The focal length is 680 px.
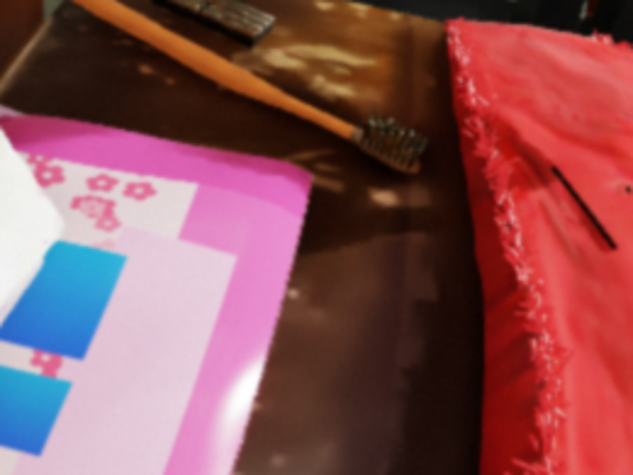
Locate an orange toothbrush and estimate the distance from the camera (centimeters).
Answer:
(256, 88), 27.3 centimeters

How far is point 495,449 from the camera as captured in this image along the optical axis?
7.28 inches

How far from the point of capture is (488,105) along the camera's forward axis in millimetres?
285

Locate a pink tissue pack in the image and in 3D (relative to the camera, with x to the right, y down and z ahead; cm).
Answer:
(98,376), at (-4.8, 3.2, 14.6)

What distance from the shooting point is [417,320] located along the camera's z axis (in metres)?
0.222

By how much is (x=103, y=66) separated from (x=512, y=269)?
0.184m

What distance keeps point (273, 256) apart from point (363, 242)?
5.9cm

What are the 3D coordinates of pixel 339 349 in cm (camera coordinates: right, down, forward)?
(0.8, 3.4, 20.9)

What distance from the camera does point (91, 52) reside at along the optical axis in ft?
0.919

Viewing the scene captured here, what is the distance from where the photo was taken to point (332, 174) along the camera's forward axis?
10.17 inches

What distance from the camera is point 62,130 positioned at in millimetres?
200

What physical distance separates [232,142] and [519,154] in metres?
0.114

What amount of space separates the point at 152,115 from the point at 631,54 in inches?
10.97

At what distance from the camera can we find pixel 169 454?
141 mm

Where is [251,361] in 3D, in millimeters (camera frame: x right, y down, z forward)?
(-15, 30, 164)

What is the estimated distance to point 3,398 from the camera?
13.7 cm
